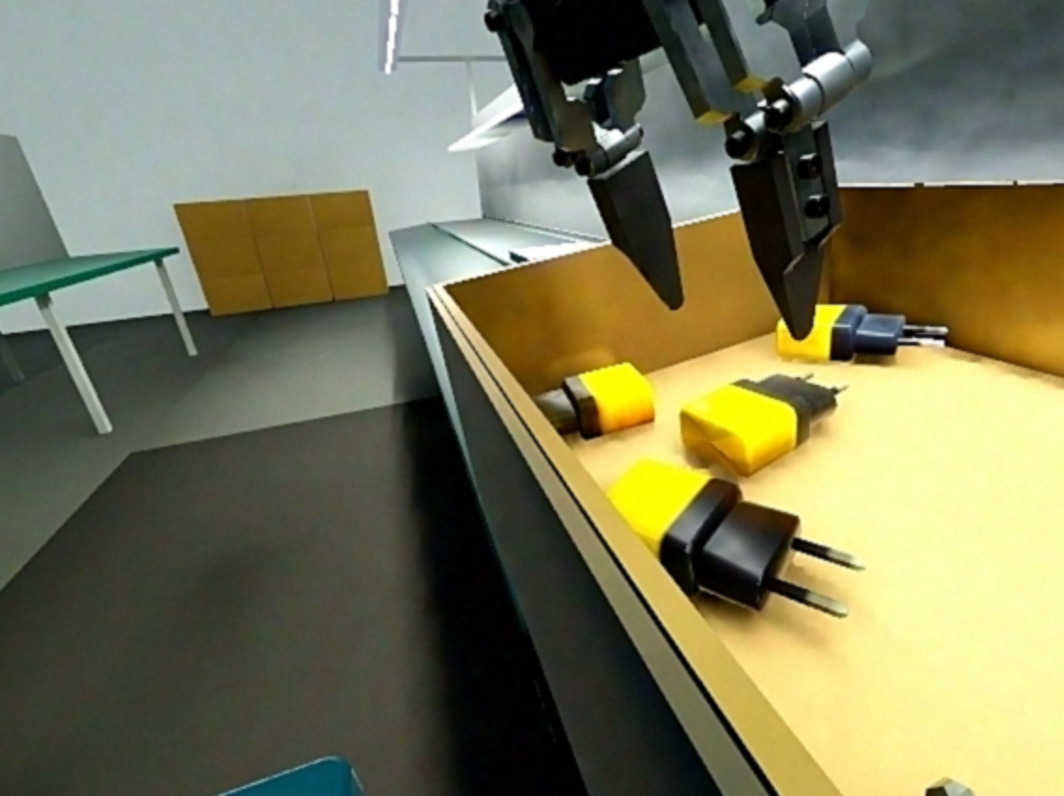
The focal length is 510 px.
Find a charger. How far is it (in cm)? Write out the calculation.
Position in the image: (780, 419)
Opposite edges: (694, 452), (825, 386)
Apparent size = sqrt((825 - 694)^2 + (452 - 386)^2) = 147 px
True size: about 6.2 cm
Distance from the camera = focal length * true size / apparent size = 510 * 6.2 / 147 = 21.5 cm
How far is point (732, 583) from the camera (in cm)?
13.8
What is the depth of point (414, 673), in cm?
115.4
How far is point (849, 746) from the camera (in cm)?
11.0
